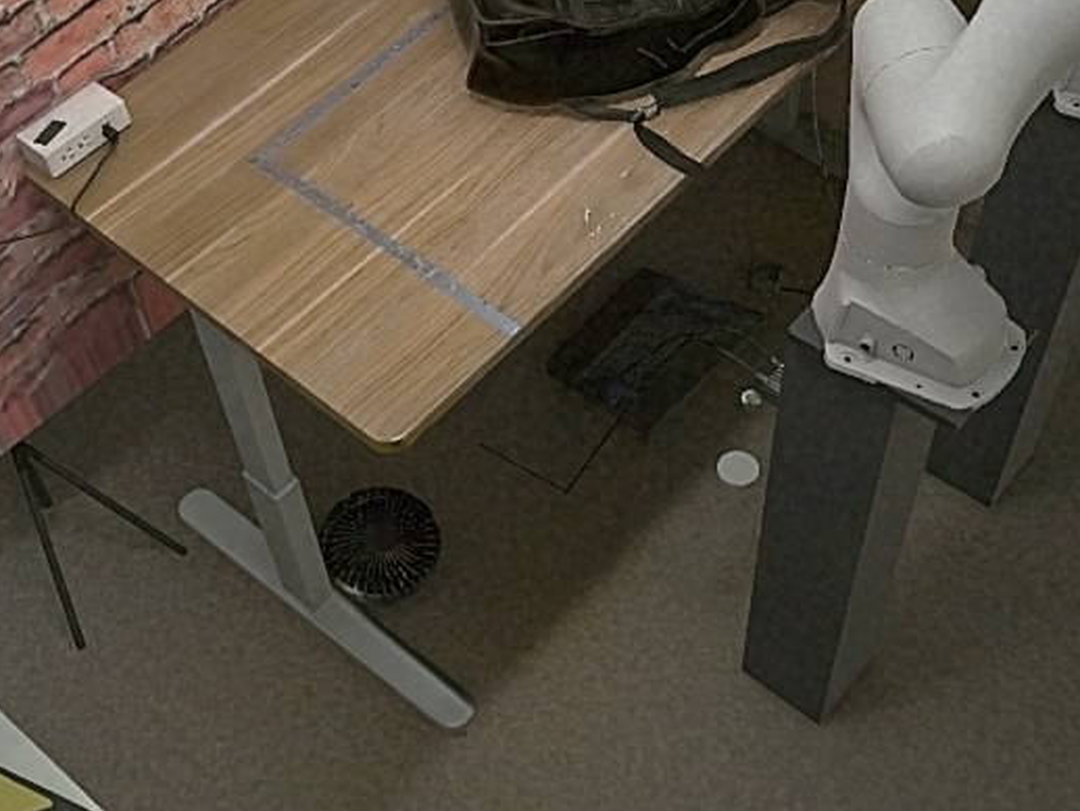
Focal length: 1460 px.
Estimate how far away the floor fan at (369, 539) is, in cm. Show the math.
Real size ≈ 21.2 cm
Endpoints: (325, 517), (435, 572)
Size in the image = sqrt((435 - 325)^2 + (572 - 517)^2) = 123 px
Depth = focal length * real size / size in the image = 1460 * 21.2 / 123 = 251.6 cm
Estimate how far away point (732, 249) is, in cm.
286.3
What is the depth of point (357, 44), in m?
2.08
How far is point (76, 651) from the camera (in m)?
2.49
